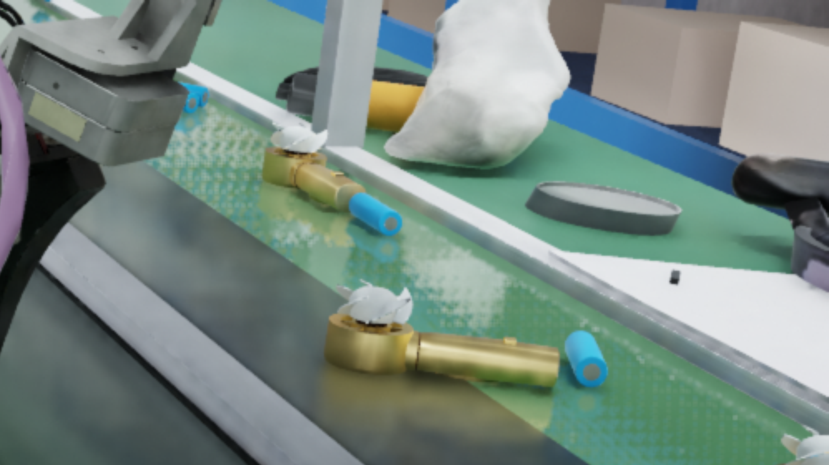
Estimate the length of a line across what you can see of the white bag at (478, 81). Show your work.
Actual span: about 10.4 cm
Edge pixels: (433, 62), (549, 110)
Apparent span = sqrt((549 - 433)^2 + (110 - 62)^2) = 126 px
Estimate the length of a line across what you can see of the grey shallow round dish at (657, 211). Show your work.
Actual span: about 11.1 cm
Edge pixels: (530, 195), (677, 220)
Apparent span = sqrt((677 - 530)^2 + (220 - 195)^2) = 149 px
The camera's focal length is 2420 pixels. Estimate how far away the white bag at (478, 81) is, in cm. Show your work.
Distance from the camera = focal length * actual span / apparent span = 2420 * 10.4 / 126 = 199.7 cm
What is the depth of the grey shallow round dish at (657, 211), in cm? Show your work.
Distance from the camera = focal length * actual span / apparent span = 2420 * 11.1 / 149 = 180.3 cm
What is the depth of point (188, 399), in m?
1.216
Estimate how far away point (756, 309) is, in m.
1.524
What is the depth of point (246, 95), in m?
2.174
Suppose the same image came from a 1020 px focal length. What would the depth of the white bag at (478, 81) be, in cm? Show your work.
Distance from the camera = focal length * actual span / apparent span = 1020 * 10.4 / 126 = 84.2 cm
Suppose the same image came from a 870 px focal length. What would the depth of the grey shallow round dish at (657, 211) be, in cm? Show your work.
Distance from the camera = focal length * actual span / apparent span = 870 * 11.1 / 149 = 64.8 cm
